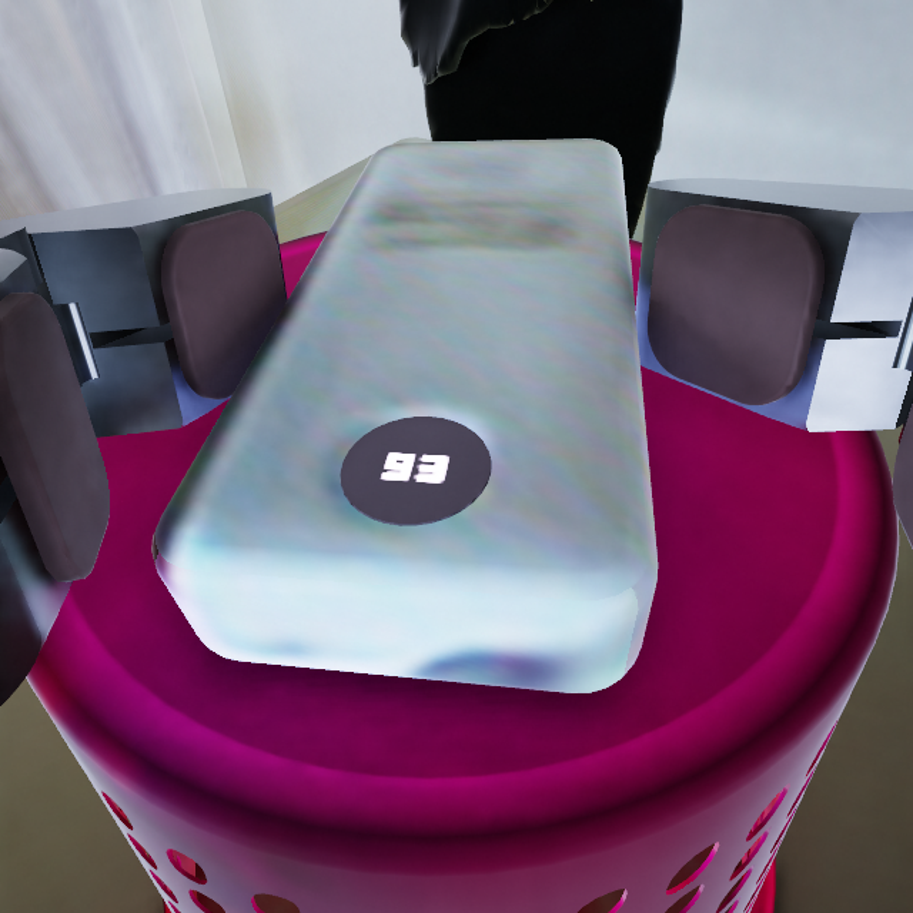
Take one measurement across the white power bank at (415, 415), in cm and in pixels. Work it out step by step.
Real size ≈ 6.5 cm
Edge pixels: (219, 415), (644, 415)
Size in the image = 644 - 219 = 425 px
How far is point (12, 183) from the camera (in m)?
1.272
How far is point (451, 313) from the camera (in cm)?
12.3
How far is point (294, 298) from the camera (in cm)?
13.1
